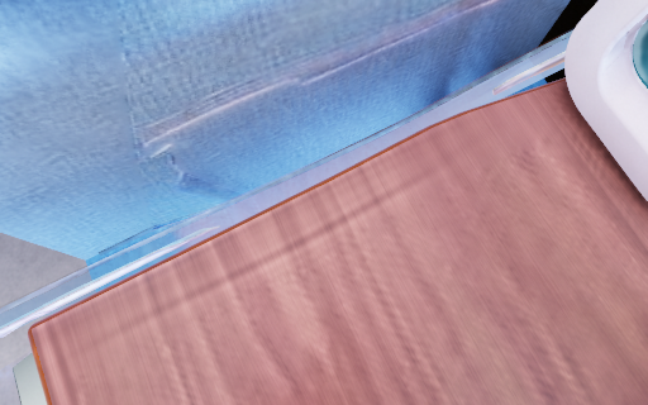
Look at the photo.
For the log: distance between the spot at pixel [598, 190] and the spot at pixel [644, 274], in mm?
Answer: 43 mm.
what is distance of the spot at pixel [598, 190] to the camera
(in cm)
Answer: 18.4 cm.
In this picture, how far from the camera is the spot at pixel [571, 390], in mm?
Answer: 162 mm.
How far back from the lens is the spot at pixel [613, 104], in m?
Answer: 0.169 m.
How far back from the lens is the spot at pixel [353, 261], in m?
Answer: 0.179 m.
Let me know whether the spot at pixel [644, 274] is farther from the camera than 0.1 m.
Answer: Yes.
